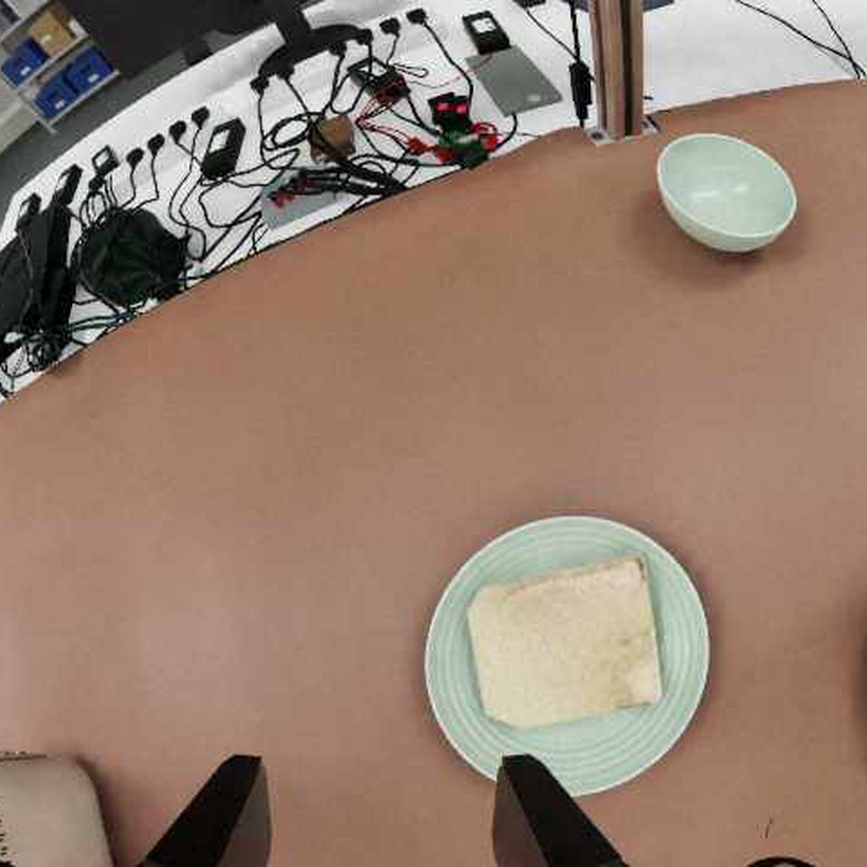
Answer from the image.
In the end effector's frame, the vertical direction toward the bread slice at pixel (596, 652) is down.
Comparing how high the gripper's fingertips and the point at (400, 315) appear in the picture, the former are lower.
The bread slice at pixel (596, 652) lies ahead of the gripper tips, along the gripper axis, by 239 millimetres.
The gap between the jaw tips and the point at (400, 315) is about 448 millimetres.
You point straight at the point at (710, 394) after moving 267 millimetres to the right and 130 millimetres up.
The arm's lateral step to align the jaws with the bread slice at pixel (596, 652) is 147 millimetres to the right.
